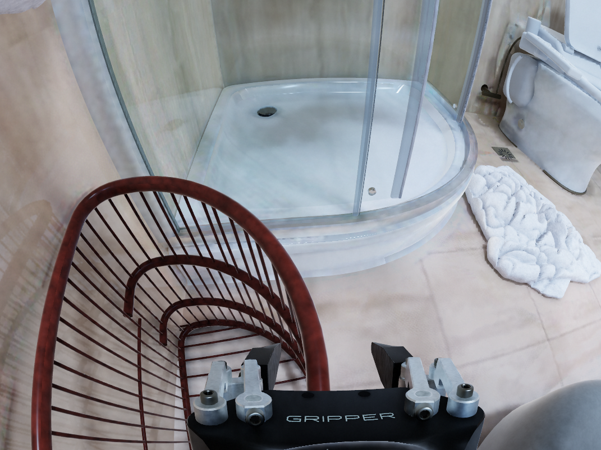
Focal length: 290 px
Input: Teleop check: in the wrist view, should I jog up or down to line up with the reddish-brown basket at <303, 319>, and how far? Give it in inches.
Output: 0.7 up
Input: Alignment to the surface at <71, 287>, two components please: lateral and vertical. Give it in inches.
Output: 11.9 to the left / 0.9 up
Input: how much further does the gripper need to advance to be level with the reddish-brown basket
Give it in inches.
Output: 0.4
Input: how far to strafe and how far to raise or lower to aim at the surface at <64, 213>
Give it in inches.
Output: 12.2 to the left / 4.4 up
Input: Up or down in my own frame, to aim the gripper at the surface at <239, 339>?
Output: down
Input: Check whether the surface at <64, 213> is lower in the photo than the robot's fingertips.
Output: no
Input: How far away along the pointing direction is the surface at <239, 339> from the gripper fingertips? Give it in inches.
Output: 15.6
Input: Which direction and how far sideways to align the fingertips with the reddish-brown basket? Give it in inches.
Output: 0.6 to the left
